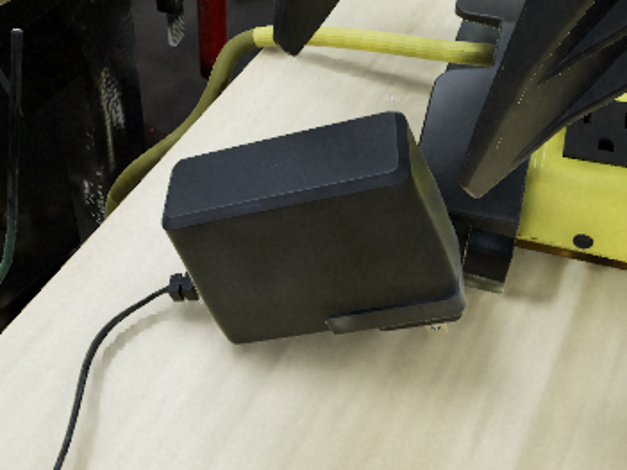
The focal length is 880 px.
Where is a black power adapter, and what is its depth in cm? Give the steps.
Location: (329, 265)
Edge pixels: (175, 248), (449, 219)
Apparent size = √((449 − 175)² + (248 − 219)²) = 276 px
Real size ≈ 8.2 cm
Distance from the camera = focal length × real size / apparent size = 880 × 8.2 / 276 = 26.1 cm
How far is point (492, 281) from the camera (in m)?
0.299
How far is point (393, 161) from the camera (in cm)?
23.8
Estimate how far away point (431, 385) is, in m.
0.276
